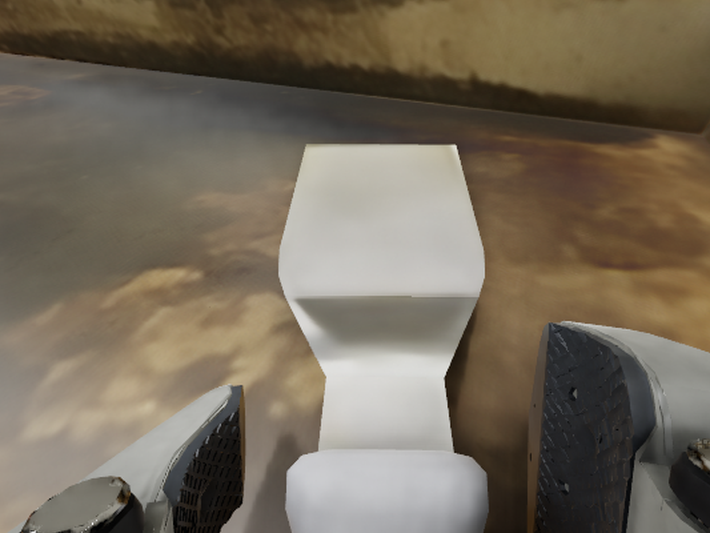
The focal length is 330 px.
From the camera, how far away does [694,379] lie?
3.9 centimetres

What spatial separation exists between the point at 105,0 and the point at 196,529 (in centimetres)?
50.4

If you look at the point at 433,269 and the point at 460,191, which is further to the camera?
the point at 460,191

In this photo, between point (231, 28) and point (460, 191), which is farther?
point (231, 28)

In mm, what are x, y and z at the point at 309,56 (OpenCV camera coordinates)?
(-40, -200, 324)

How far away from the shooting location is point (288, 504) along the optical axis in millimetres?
56

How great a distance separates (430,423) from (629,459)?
3.5 cm

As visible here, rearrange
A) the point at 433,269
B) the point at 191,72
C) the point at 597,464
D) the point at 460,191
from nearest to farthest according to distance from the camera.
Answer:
1. the point at 597,464
2. the point at 433,269
3. the point at 460,191
4. the point at 191,72

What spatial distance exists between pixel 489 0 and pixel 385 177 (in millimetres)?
172

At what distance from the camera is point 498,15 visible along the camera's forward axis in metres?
0.25

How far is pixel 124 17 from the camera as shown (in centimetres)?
37.5

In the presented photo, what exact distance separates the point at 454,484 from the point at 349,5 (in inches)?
13.57

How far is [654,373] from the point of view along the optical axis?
1.58 inches

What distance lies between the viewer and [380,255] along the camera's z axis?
0.16m

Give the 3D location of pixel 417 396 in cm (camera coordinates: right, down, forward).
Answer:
(1.4, 2.9, 7.1)

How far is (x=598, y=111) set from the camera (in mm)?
261

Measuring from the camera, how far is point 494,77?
0.28 meters
